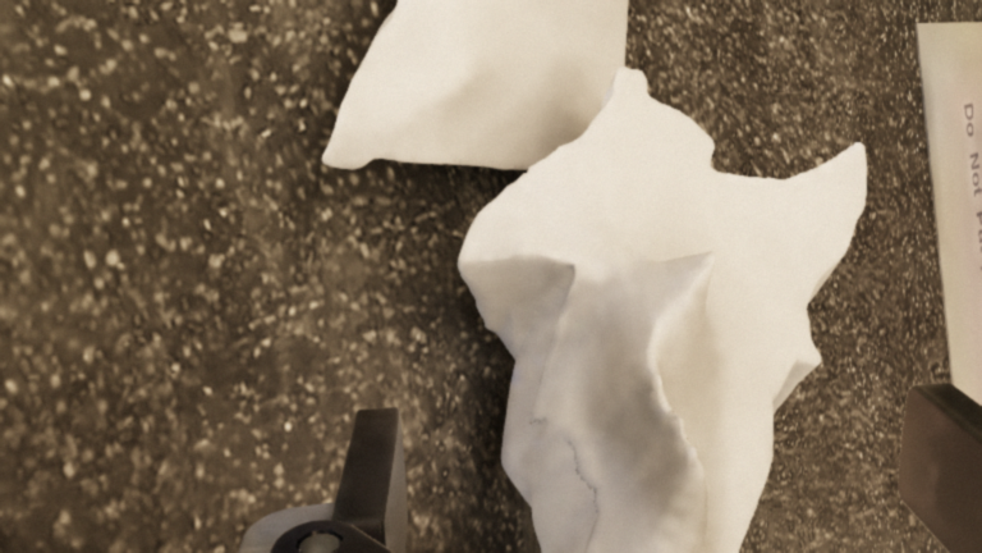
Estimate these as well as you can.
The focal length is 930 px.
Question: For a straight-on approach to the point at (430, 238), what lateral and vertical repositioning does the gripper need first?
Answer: 4.0 cm left, 1.2 cm up

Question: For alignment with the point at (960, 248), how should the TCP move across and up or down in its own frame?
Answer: 21.5 cm right, 4.3 cm down

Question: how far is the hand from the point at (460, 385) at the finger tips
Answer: 9.4 cm

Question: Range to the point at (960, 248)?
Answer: 45.4 cm

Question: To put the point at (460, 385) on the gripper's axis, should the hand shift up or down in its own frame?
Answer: down

